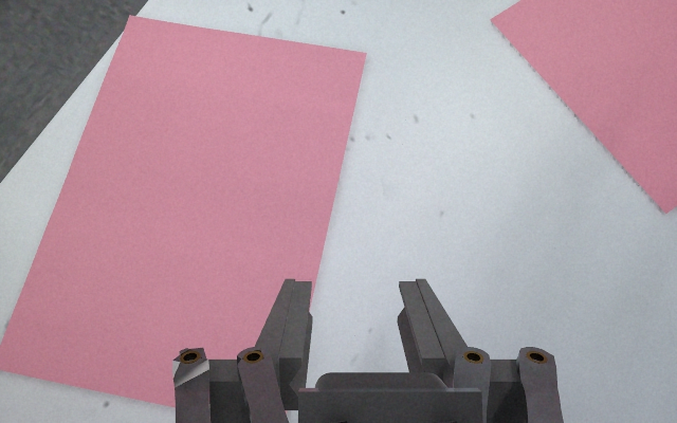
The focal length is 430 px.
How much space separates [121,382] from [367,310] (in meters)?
0.179

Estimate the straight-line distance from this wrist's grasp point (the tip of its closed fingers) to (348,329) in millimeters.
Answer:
118

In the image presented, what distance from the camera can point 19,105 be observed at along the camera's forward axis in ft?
4.049

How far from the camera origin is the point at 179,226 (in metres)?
0.324

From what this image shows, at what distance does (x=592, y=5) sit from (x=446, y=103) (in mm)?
161

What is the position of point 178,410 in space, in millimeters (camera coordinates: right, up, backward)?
(-41, -51, -109)

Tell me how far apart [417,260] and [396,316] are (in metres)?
0.044

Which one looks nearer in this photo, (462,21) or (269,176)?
(269,176)

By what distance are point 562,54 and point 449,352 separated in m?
0.321

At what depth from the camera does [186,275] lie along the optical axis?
0.314m

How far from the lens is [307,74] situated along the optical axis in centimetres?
35.7

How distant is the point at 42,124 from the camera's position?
3.996 ft

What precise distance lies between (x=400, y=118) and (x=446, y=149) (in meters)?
0.045

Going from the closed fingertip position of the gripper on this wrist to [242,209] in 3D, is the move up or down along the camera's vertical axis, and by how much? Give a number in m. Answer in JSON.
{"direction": "up", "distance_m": 0.042}

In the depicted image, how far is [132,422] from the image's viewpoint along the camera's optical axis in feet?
0.956

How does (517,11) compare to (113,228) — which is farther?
(517,11)

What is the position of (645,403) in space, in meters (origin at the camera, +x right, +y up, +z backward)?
(0.210, -0.131, -0.291)

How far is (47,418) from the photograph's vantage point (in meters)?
0.293

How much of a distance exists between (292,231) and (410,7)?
223mm

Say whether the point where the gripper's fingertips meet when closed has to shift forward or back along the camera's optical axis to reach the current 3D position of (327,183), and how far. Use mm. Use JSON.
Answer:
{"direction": "forward", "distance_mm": 136}

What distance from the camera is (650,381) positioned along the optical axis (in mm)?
295

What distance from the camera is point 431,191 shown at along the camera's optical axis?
1.087 ft

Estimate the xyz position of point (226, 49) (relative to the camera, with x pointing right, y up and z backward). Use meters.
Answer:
(-0.095, 0.138, -0.364)

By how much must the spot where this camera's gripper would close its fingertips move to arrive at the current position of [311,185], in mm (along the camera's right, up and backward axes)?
(-29, 61, -135)

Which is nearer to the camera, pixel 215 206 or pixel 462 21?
pixel 215 206
